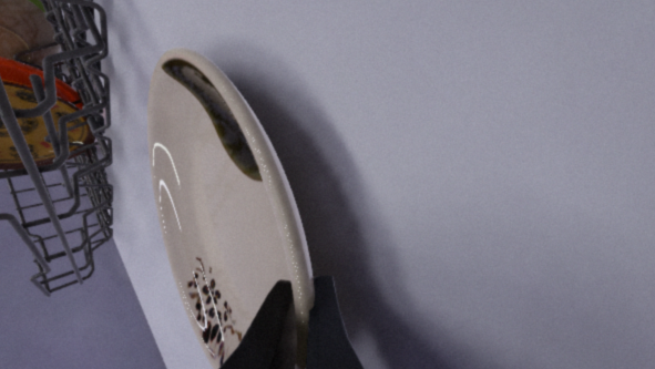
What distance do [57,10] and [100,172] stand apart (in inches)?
7.13

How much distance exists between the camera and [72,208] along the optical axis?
0.251 m

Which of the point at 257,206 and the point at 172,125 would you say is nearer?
the point at 257,206

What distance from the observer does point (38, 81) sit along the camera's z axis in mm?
152

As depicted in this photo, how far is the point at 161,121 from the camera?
146 mm

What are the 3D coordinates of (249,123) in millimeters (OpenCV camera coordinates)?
(-20, -15, 70)

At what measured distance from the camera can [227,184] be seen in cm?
12.6

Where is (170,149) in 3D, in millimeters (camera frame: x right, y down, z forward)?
(-90, -20, 159)

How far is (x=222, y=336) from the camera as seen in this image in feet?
0.499

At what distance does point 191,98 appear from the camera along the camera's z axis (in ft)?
0.406

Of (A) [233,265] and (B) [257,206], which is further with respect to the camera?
(A) [233,265]

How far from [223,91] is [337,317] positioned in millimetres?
65

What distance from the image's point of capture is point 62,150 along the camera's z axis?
0.641ft

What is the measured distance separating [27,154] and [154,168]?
2.72 inches

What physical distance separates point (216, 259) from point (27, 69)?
0.295 metres

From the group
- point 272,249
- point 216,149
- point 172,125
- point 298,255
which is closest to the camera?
point 298,255

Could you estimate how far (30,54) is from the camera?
33.9 cm
